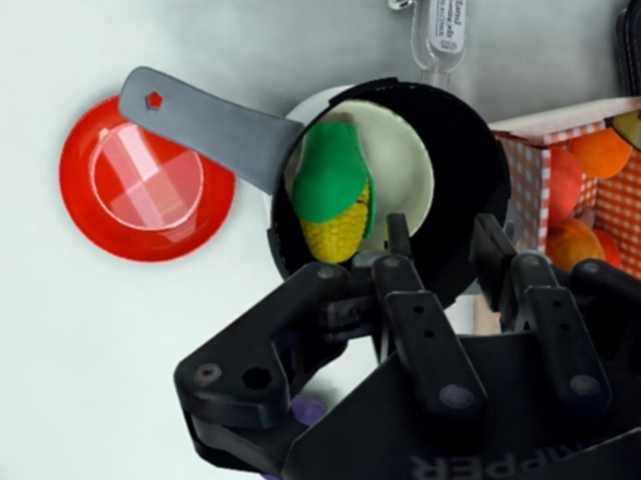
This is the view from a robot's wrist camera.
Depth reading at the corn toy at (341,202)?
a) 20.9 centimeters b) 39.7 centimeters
a

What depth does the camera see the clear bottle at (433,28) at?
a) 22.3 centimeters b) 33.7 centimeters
a

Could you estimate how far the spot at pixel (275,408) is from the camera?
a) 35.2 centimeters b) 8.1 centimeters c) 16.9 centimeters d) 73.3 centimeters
b

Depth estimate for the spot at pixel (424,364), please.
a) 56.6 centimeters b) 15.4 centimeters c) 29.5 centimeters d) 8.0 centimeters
d

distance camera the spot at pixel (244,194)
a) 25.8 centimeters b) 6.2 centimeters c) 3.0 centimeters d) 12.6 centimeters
a

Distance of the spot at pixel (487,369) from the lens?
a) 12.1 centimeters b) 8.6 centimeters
b

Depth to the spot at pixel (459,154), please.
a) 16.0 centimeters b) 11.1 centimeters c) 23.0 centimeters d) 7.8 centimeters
c

